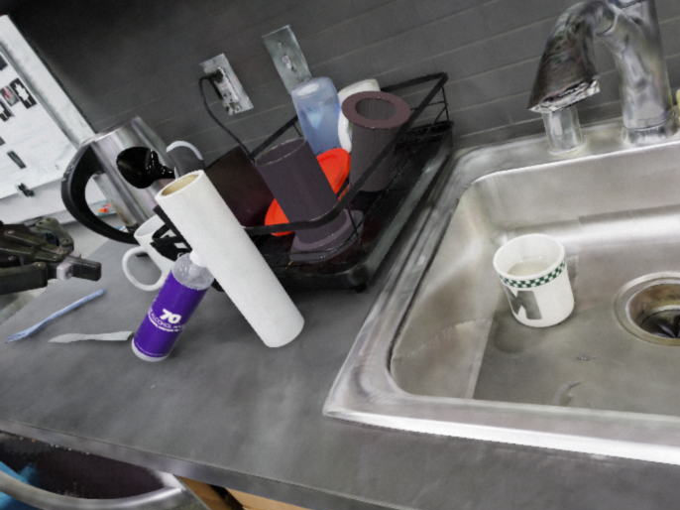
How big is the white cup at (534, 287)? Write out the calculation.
Physical size ≈ 11.3 cm
Edges: (524, 235), (542, 327)
Size in the image = sqrt((542 - 524)^2 + (327 - 235)^2) = 94 px
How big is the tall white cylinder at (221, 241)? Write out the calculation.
Physical size ≈ 20.8 cm
Edges: (175, 180), (294, 338)
Size in the image = sqrt((294 - 175)^2 + (338 - 180)^2) = 198 px
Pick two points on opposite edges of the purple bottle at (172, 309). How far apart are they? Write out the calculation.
Physical size ≈ 4.8 cm
Edges: (154, 298), (190, 320)
Size in the image = sqrt((190 - 154)^2 + (320 - 298)^2) = 42 px
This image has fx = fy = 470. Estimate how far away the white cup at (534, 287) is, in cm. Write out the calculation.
Distance from the camera = focal length * physical size / size in the image = 470 * 11.3 / 94 = 56.5 cm
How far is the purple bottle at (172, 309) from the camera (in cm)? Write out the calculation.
Distance from the camera = focal length * physical size / size in the image = 470 * 4.8 / 42 = 53.7 cm
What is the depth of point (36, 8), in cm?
99.3
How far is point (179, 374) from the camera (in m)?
0.558
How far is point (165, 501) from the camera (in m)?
0.526
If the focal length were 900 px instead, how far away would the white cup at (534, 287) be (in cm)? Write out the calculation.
Distance from the camera = focal length * physical size / size in the image = 900 * 11.3 / 94 = 108.2 cm
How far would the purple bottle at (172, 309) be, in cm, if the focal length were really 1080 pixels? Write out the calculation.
Distance from the camera = focal length * physical size / size in the image = 1080 * 4.8 / 42 = 123.4 cm
